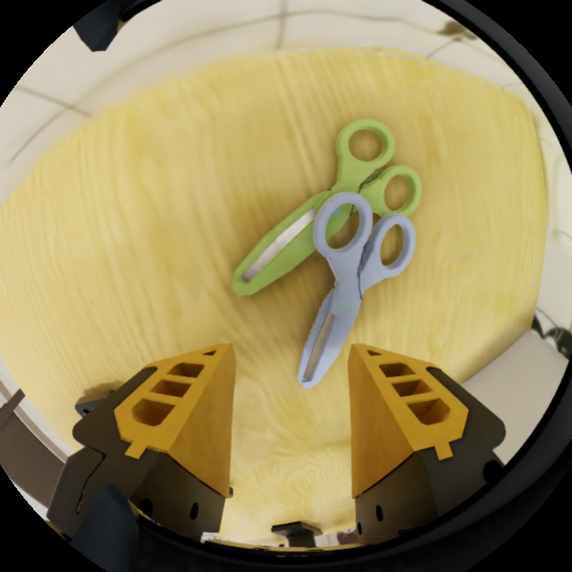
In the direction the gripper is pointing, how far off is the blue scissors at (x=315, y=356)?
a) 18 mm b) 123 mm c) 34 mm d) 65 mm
c
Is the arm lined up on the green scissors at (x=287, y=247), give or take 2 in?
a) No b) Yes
b
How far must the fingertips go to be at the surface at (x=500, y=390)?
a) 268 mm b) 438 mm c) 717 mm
a
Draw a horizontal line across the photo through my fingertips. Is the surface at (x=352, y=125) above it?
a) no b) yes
b
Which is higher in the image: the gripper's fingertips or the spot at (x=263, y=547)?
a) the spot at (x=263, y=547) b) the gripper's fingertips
b
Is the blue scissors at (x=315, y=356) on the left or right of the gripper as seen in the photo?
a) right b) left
a
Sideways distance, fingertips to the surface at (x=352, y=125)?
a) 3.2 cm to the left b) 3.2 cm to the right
b
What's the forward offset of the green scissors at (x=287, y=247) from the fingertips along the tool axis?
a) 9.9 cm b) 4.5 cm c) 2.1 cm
b
